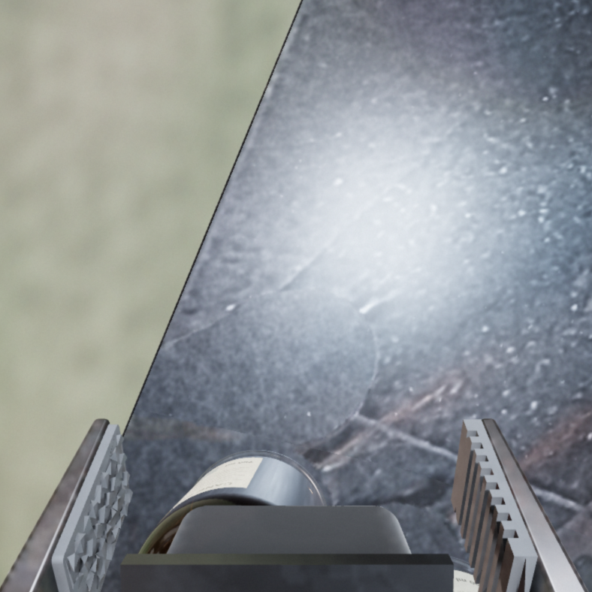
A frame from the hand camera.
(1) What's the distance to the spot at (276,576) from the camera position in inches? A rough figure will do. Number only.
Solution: 2
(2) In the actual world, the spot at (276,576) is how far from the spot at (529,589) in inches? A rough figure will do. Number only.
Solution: 3
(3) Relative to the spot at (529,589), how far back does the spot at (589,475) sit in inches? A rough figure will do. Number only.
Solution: 12
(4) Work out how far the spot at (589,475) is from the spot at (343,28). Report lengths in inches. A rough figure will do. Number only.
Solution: 14
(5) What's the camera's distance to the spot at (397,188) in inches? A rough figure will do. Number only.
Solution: 17
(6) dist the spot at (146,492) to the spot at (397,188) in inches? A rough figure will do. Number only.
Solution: 11
